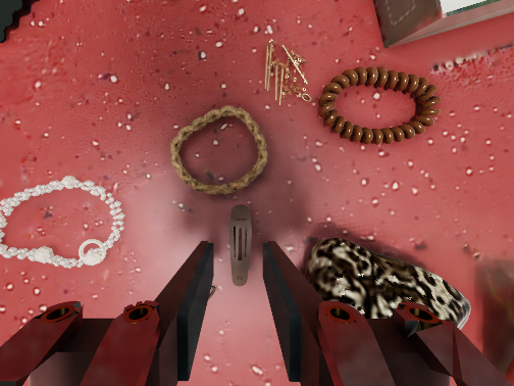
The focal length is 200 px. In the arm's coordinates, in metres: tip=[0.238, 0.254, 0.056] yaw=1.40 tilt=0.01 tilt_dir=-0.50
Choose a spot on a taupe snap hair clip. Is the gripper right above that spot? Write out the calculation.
Taupe snap hair clip: pixel (238, 268)
Going straight down, the gripper lands at: (238, 249)
Offset right in the image ≈ 0.000 m
Offset up in the image ≈ -0.011 m
Image right, in the arm's axes = (cos(yaw), sin(yaw)) = (cos(1.40), sin(1.40)) = (0.170, 0.985)
Image up, in the arm's axes = (-sin(yaw), cos(yaw)) = (-0.985, 0.170)
Move = offset right × image right + offset up × image up = 0.000 × (0.170, 0.985) + (-0.011) × (-0.985, 0.170) = (0.011, -0.002) m
New position = tip + move = (0.238, 0.254) + (0.011, -0.002) = (0.249, 0.252) m
Distance to move = √(0.011² + (-0.002)²) = 0.011 m
Lined up (within 0.02 m)? 0.011 < 0.02, so yes
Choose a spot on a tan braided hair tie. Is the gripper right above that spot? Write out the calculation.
Tan braided hair tie: pixel (237, 184)
Going straight down, the gripper lands at: (238, 249)
Offset right in the image ≈ -0.001 m
Offset up in the image ≈ 0.042 m
Image right, in the arm's axes = (cos(yaw), sin(yaw)) = (cos(1.40), sin(1.40)) = (0.170, 0.985)
Image up, in the arm's axes = (-sin(yaw), cos(yaw)) = (-0.985, 0.170)
Move = offset right × image right + offset up × image up = -0.001 × (0.170, 0.985) + 0.042 × (-0.985, 0.170) = (-0.042, 0.006) m
New position = tip + move = (0.238, 0.254) + (-0.042, 0.006) = (0.196, 0.260) m
Distance to move = √((-0.042)² + 0.006²) = 0.042 m
Lined up (within 0.02 m)? 0.042 ≥ 0.02, so no
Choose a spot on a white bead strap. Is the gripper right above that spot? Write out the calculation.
White bead strap: pixel (92, 253)
Going straight down, the gripper lands at: (238, 249)
Offset right in the image ≈ -0.092 m
Offset up in the image ≈ -0.002 m
Image right, in the arm's axes = (cos(yaw), sin(yaw)) = (cos(1.40), sin(1.40)) = (0.170, 0.985)
Image up, in the arm's axes = (-sin(yaw), cos(yaw)) = (-0.985, 0.170)
Move = offset right × image right + offset up × image up = -0.092 × (0.170, 0.985) + (-0.002) × (-0.985, 0.170) = (-0.014, -0.091) m
New position = tip + move = (0.238, 0.254) + (-0.014, -0.091) = (0.224, 0.163) m
Distance to move = √((-0.014)² + (-0.091)²) = 0.092 m
Lined up (within 0.02 m)? 0.092 ≥ 0.02, so no
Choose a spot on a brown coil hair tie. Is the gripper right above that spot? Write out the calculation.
Brown coil hair tie: pixel (390, 134)
Going straight down, the gripper lands at: (238, 249)
Offset right in the image ≈ 0.089 m
Offset up in the image ≈ 0.072 m
Image right, in the arm's axes = (cos(yaw), sin(yaw)) = (cos(1.40), sin(1.40)) = (0.170, 0.985)
Image up, in the arm's axes = (-sin(yaw), cos(yaw)) = (-0.985, 0.170)
Move = offset right × image right + offset up × image up = 0.089 × (0.170, 0.985) + 0.072 × (-0.985, 0.170) = (-0.056, 0.100) m
New position = tip + move = (0.238, 0.254) + (-0.056, 0.100) = (0.182, 0.354) m
Distance to move = √((-0.056)² + 0.100²) = 0.115 m
Lined up (within 0.02 m)? 0.115 ≥ 0.02, so no
